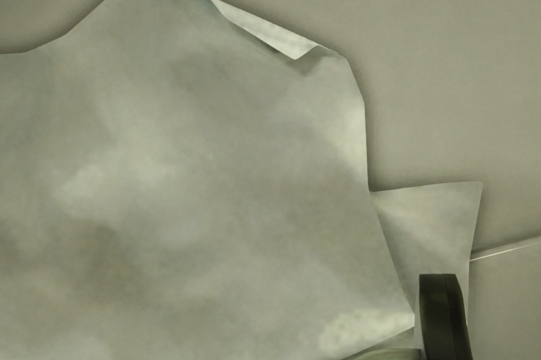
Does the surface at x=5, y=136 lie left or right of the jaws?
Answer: left
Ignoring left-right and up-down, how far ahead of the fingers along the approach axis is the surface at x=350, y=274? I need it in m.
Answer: 0.047 m
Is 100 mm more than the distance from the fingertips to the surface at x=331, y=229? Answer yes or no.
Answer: yes
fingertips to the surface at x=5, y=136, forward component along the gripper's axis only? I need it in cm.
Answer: 4.2 cm
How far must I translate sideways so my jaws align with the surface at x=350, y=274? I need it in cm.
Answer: 3.4 cm to the left
